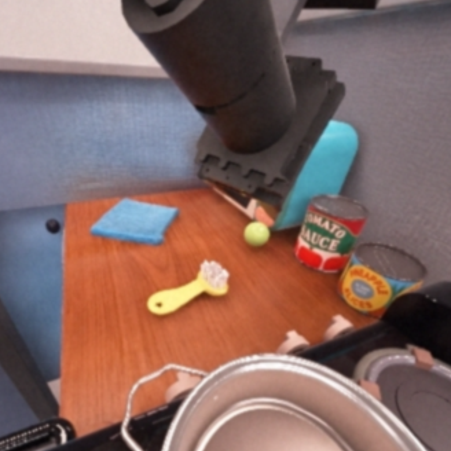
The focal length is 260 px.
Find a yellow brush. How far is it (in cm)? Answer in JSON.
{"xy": [212, 285], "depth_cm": 28.1}
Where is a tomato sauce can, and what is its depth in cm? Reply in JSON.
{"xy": [318, 246], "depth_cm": 31.9}
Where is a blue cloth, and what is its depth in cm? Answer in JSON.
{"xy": [140, 219], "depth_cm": 40.6}
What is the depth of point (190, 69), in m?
0.115
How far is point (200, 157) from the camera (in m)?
0.206
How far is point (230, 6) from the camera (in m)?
0.095
